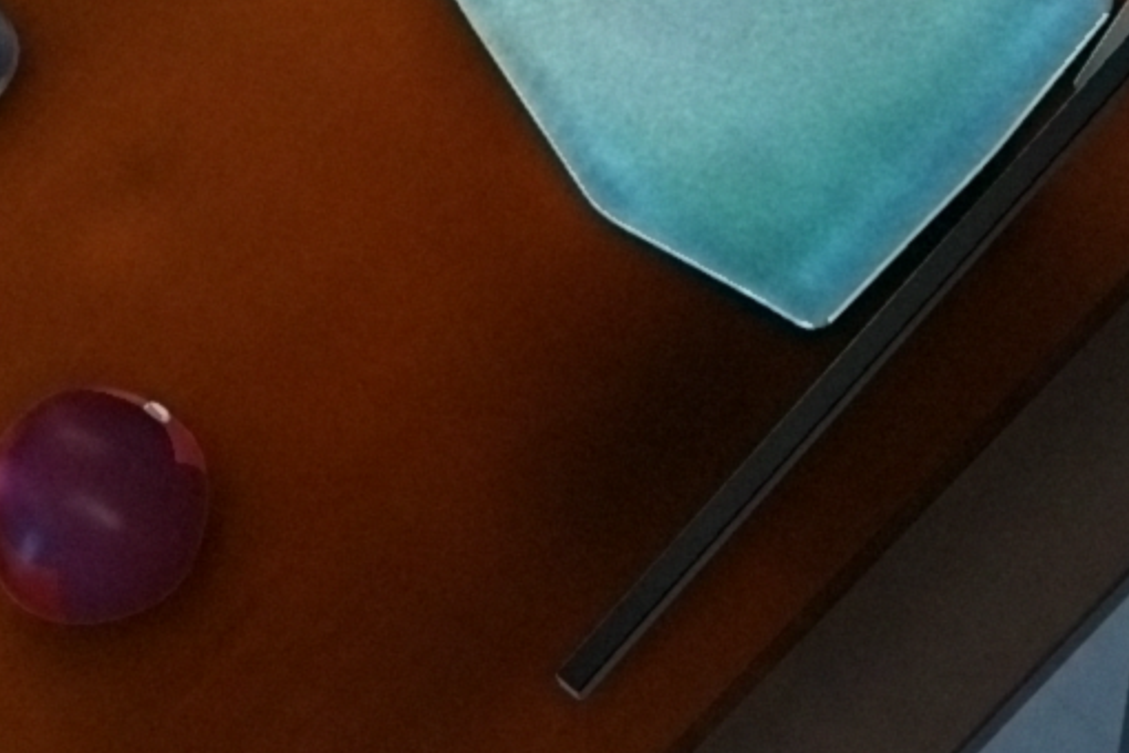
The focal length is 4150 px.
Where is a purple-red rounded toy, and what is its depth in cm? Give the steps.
Location: (105, 525)
Edge pixels: (89, 385), (89, 623)
Span in pixels = 623 − 385 = 238 px
True span ≈ 4.4 cm
Depth = focal length × true span / span in pixels = 4150 × 4.4 / 238 = 76.7 cm
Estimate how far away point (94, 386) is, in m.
0.772
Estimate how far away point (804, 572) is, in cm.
78.2
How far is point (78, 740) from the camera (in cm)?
78.1
